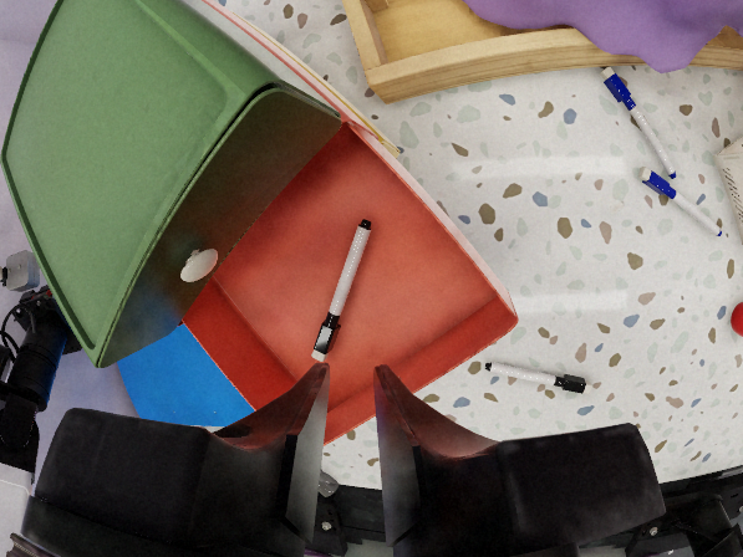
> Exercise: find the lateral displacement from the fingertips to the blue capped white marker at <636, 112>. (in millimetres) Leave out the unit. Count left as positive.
-239
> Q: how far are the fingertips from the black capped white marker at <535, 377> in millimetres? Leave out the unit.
238
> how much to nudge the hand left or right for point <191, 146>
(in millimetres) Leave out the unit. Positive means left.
+59
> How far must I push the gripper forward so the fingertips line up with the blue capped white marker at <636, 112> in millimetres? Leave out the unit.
177
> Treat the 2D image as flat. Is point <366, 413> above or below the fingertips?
below
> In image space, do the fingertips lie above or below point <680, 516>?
above
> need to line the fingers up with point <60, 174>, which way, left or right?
left
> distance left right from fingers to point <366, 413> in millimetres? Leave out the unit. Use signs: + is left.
-10
